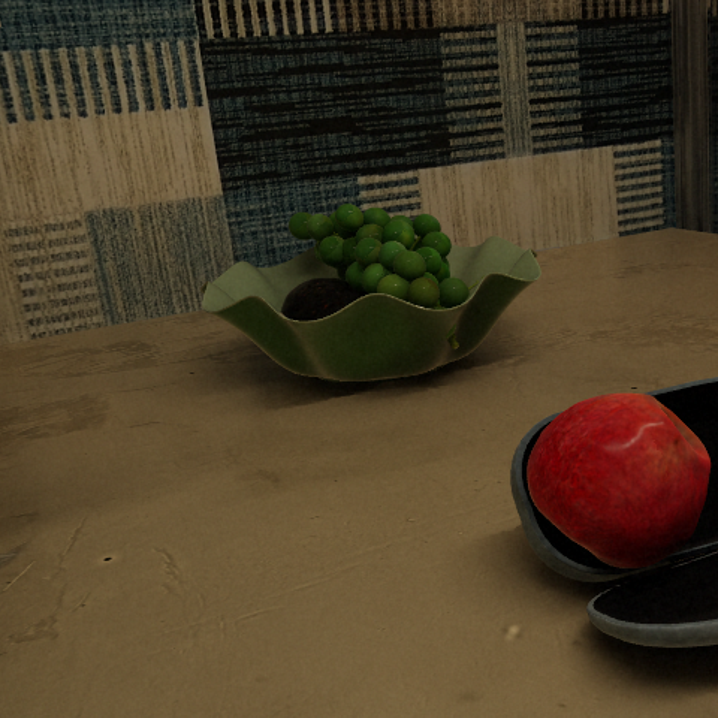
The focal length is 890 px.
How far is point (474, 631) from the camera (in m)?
0.293
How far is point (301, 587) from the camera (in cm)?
33.0
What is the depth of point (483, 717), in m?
0.252
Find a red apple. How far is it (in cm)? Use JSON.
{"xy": [646, 501], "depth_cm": 27.7}
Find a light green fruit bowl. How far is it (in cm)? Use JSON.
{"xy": [392, 326], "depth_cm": 51.4}
